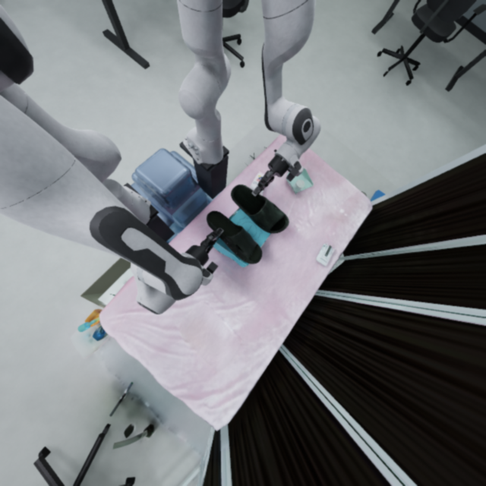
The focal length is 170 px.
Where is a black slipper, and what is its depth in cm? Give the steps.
Pixel: (247, 248)
Opposite edges: (210, 212), (259, 261)
Size in the image = √((259 - 210)² + (261 - 212)²) = 69 px
Physical size ≈ 28.1 cm
Distance = focal length × physical size / size in the image = 170 × 28.1 / 69 = 69.2 cm
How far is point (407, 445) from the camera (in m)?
0.456
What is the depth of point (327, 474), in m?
0.528
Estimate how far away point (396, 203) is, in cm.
117.6
